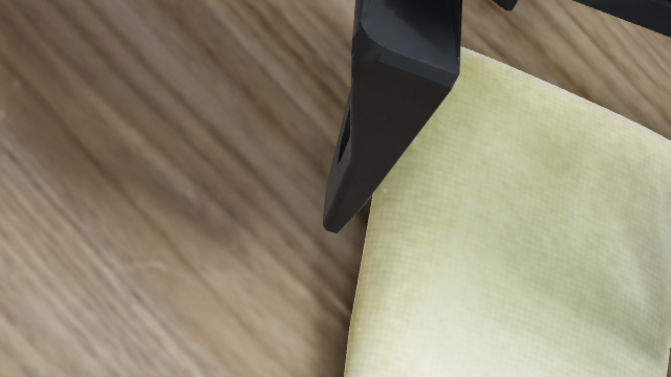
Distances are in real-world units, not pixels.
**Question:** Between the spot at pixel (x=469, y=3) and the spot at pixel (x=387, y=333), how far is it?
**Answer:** 0.110 m.

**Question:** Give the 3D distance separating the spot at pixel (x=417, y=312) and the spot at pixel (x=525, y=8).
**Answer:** 0.110 m.

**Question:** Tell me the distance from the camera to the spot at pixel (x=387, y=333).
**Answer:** 0.451 m.

